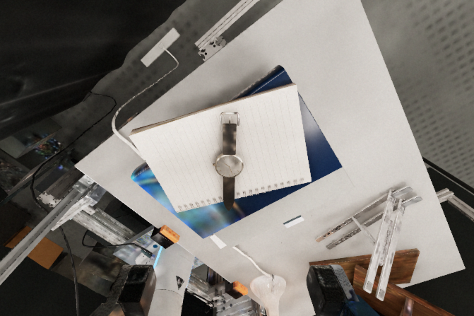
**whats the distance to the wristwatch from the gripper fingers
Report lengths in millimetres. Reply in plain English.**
Approximately 141 millimeters.

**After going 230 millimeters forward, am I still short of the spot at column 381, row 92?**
Yes.

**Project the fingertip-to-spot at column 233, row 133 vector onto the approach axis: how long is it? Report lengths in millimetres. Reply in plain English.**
The spot at column 233, row 133: 137 millimeters.

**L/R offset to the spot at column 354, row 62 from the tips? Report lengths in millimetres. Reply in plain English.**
Roughly 215 millimeters to the right for the spot at column 354, row 62.

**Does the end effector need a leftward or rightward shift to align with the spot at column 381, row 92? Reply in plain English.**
Looks like right.

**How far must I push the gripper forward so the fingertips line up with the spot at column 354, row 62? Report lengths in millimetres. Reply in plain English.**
Approx. 300 millimeters.

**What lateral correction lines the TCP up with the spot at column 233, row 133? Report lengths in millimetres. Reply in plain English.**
Roughly 5 millimeters to the right.

